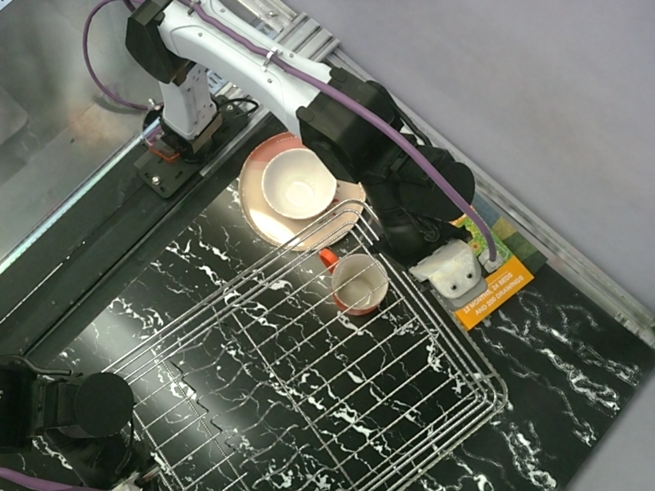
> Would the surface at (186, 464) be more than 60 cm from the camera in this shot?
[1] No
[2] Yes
[2] Yes
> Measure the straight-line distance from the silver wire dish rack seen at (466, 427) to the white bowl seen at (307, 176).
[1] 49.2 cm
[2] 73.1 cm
[1] 49.2 cm
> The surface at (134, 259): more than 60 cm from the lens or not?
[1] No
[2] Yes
[2] Yes
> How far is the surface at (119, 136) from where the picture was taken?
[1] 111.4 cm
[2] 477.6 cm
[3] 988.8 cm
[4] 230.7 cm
[1] 111.4 cm
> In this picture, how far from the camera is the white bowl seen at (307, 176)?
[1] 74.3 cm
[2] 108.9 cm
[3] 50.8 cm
[2] 108.9 cm
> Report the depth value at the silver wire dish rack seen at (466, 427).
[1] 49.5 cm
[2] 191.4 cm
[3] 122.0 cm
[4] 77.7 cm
[4] 77.7 cm
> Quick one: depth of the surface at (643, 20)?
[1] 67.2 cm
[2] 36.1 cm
[1] 67.2 cm
